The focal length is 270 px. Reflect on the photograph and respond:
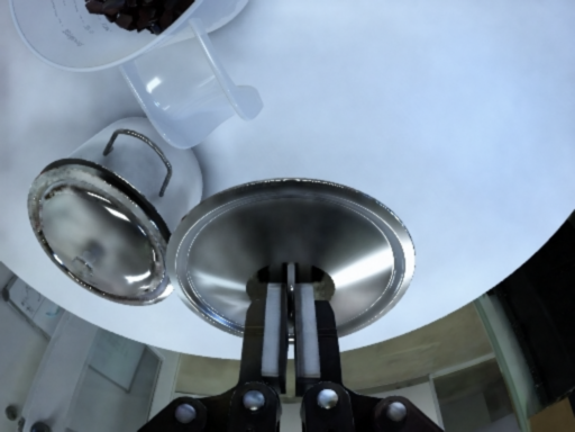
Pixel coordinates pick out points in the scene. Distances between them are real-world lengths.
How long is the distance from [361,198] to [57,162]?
13.0 centimetres

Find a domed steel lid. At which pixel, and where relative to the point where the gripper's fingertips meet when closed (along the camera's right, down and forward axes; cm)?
(111, 260), offset (-9.1, -0.9, 1.6)

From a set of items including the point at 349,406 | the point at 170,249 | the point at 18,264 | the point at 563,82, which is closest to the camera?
the point at 349,406

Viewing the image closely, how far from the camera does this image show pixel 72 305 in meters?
0.298

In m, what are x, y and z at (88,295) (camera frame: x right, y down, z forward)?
(-0.256, 0.102, 0.275)

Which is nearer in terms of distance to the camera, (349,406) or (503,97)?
(349,406)

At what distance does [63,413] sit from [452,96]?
125.2cm

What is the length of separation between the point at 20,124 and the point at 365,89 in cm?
26.5

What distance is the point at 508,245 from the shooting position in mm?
218

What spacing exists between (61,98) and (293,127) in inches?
6.60

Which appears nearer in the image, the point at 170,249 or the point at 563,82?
the point at 170,249

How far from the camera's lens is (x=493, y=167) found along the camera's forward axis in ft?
0.543

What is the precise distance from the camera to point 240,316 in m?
0.121

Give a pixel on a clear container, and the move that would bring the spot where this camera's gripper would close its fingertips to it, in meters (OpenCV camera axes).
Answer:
(55, 29), offset (-0.085, -0.098, -0.046)

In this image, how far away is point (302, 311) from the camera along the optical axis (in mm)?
84

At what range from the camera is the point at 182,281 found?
0.104 m

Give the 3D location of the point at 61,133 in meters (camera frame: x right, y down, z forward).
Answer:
(-0.170, -0.062, 0.149)

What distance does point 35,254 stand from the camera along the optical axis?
23.4 centimetres

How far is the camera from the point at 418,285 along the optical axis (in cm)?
24.8
